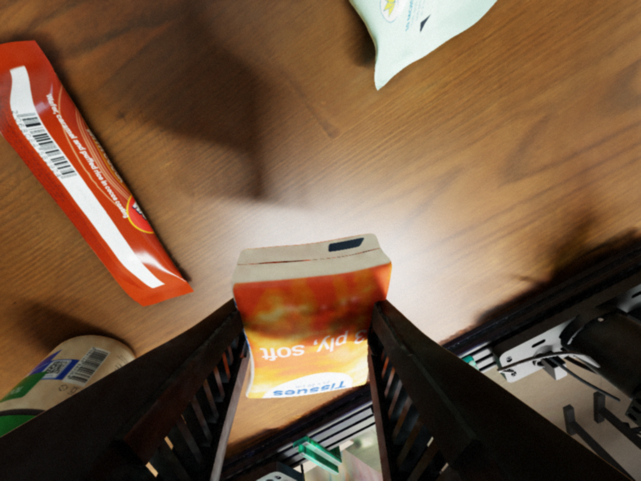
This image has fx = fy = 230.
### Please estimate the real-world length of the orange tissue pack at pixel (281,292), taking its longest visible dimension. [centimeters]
6.6

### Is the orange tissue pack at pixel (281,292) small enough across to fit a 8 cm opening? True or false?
true

